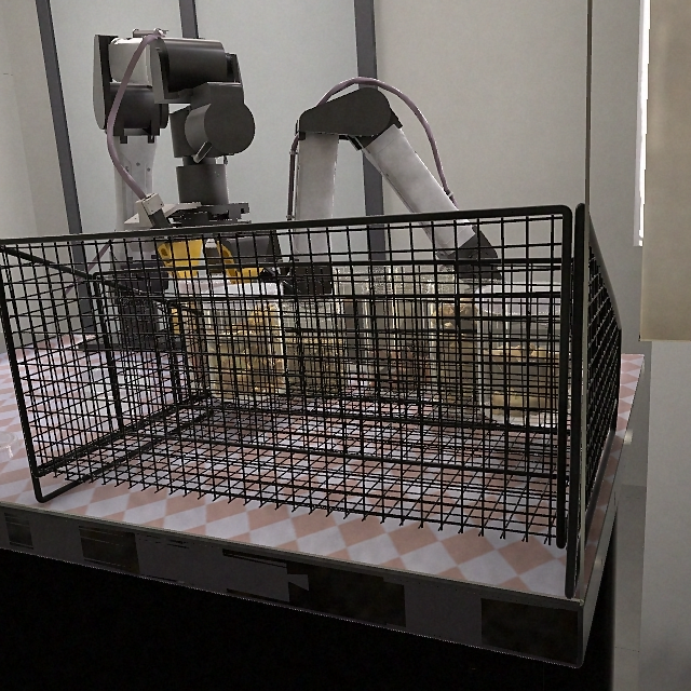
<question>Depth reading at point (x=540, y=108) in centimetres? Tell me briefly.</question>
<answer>221.3 centimetres from the camera.</answer>
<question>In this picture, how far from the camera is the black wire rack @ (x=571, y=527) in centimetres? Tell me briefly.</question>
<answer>Close to 38.4 centimetres.</answer>
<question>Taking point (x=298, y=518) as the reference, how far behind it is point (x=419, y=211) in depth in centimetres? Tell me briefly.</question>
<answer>Roughly 48.1 centimetres.</answer>
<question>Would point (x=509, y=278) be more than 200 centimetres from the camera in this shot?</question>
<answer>yep</answer>
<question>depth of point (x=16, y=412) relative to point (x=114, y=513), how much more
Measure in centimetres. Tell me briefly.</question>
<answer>28.5 centimetres more distance.</answer>
